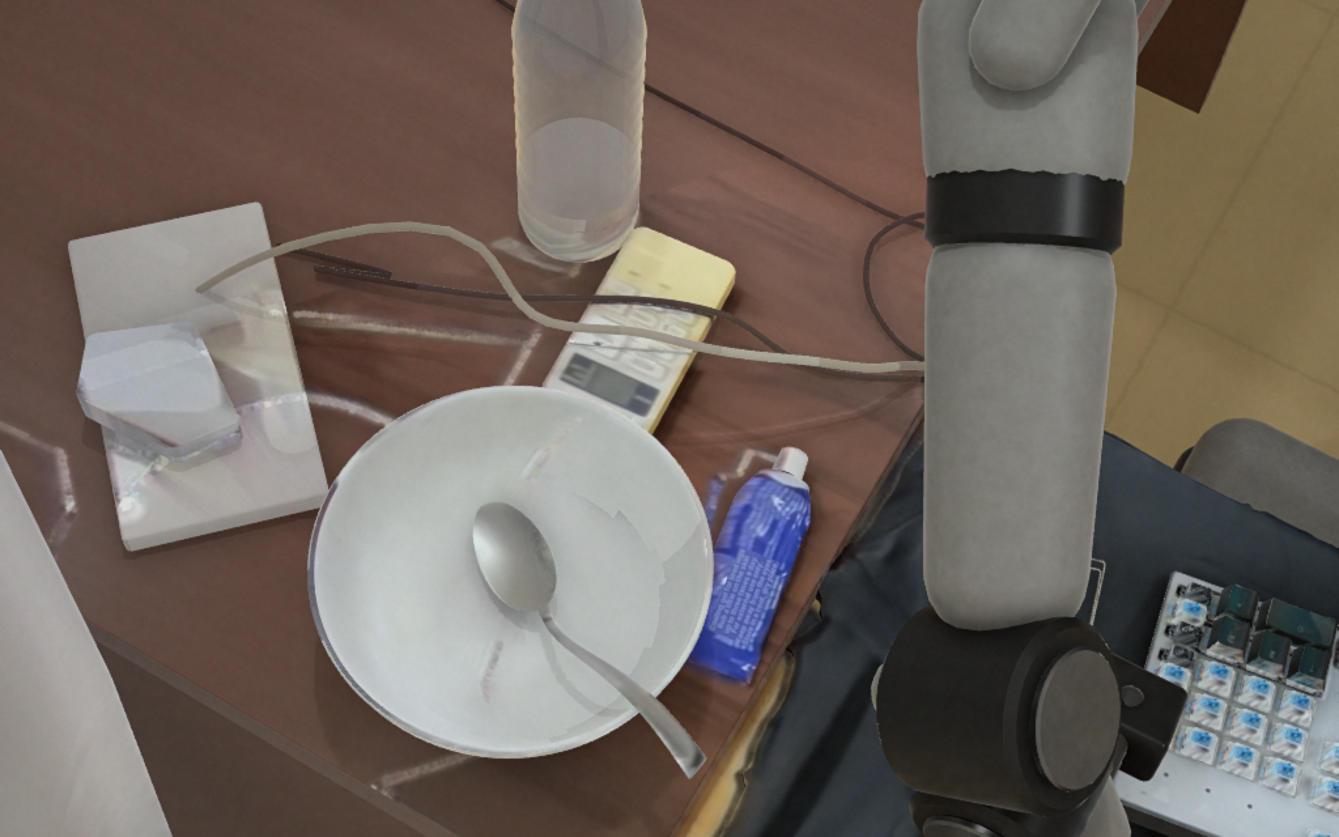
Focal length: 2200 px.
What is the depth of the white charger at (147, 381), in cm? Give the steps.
Actual span ≈ 7.1 cm
Edges: (127, 329), (180, 462)
Span in the image = √((180 - 127)² + (462 - 329)²) = 143 px
Distance = focal length · actual span / span in the image = 2200 · 7.1 / 143 = 109.2 cm
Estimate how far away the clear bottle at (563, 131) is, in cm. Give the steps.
Actual span ≈ 6.0 cm
Edges: (515, 131), (642, 131)
Span in the image = 642 - 515 = 127 px
Distance = focal length · actual span / span in the image = 2200 · 6.0 / 127 = 103.9 cm
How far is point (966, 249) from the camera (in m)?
0.700
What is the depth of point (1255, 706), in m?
1.005
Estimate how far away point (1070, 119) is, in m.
0.687
